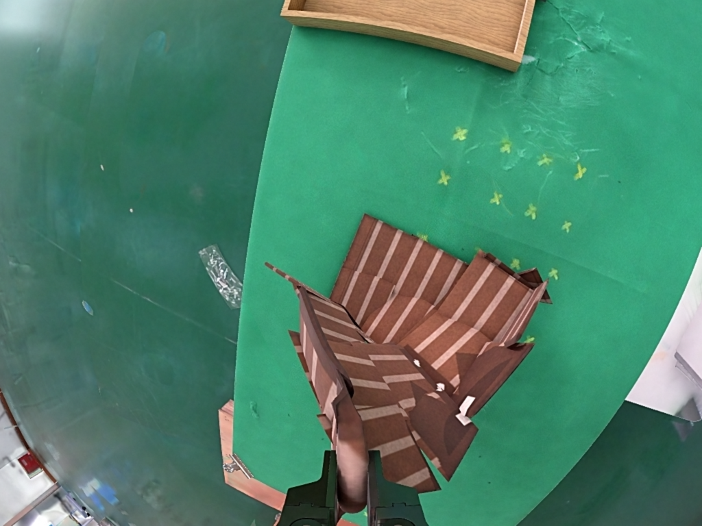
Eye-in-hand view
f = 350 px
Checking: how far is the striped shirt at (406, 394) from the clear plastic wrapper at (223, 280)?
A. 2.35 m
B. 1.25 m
B
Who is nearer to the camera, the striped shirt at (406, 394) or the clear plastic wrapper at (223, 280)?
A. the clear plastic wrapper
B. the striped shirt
B
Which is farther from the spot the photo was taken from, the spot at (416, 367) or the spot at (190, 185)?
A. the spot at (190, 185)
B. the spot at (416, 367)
A
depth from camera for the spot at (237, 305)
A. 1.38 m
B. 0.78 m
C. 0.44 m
A
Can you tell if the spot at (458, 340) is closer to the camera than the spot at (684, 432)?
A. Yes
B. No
A
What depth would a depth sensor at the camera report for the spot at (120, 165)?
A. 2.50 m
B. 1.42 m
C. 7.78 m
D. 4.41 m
B
